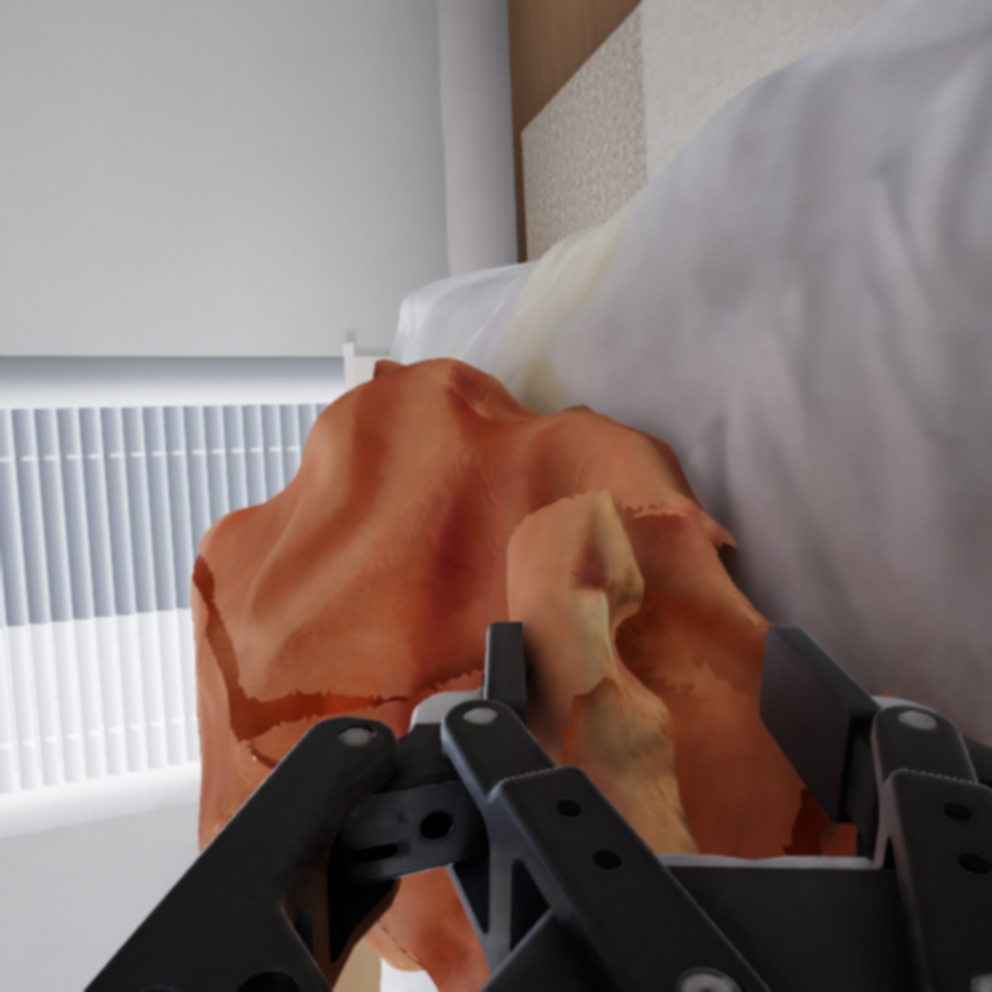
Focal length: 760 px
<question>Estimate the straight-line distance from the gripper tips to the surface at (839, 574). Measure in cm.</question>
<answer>Approximately 6.1 centimetres</answer>
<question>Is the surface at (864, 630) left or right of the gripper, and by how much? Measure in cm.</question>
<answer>Right 5.8 centimetres</answer>
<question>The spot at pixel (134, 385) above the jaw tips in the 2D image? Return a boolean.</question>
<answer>True</answer>
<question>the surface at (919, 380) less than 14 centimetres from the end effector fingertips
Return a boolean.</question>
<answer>True</answer>
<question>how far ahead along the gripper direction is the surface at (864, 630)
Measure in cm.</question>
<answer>Approximately 1.8 centimetres</answer>
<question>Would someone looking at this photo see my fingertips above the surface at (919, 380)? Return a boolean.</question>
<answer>False</answer>
